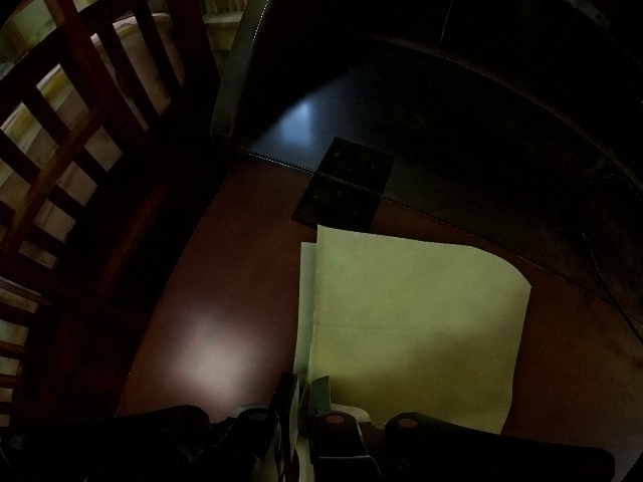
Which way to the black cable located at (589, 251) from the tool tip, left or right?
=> right
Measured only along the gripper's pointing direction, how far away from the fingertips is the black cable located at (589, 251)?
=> 2.0 centimeters
